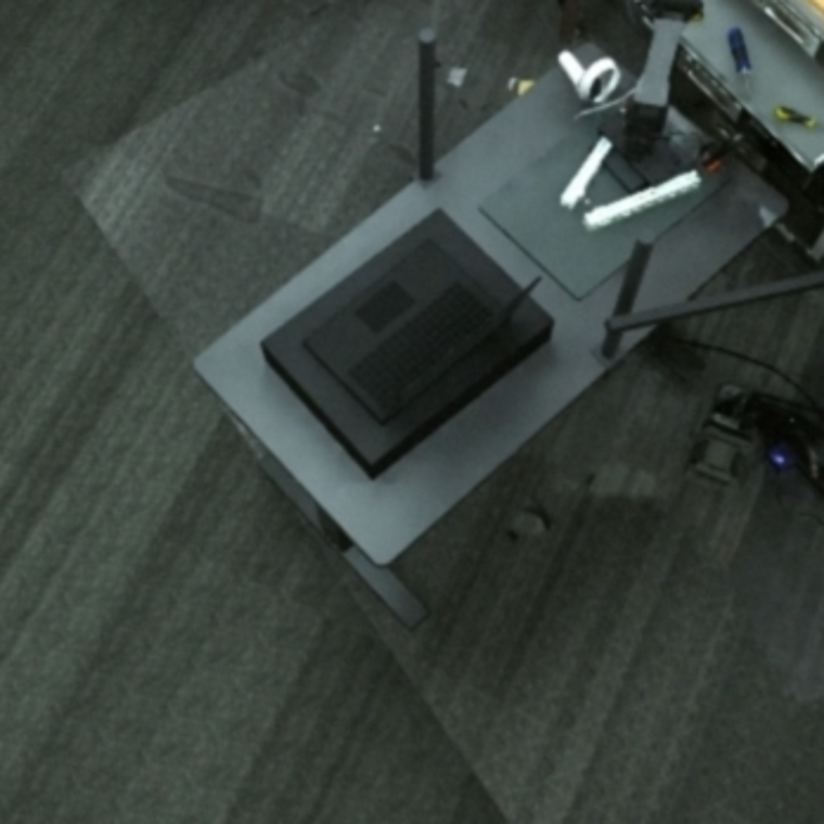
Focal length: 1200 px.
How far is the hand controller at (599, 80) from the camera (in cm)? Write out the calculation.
True size ≈ 11.1 cm
Endpoints: (568, 75), (617, 83)
Size in the image = √((617 - 568)² + (83 - 75)²) = 50 px
Distance from the camera = focal length · true size / size in the image = 1200 · 11.1 / 50 = 266.4 cm
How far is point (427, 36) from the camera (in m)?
2.25
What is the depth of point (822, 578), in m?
3.04
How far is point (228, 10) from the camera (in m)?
3.83
